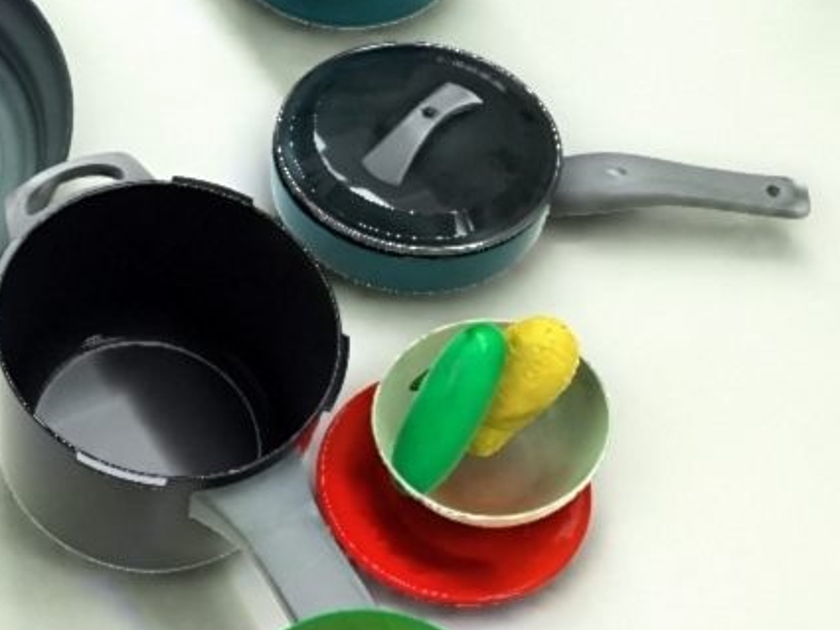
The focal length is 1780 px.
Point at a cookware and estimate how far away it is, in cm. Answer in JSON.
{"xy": [467, 172], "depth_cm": 68.2}
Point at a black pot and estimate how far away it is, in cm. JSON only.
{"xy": [206, 382], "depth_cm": 65.3}
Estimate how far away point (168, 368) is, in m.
0.654
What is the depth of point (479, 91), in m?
0.711
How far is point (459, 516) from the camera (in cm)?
58.6
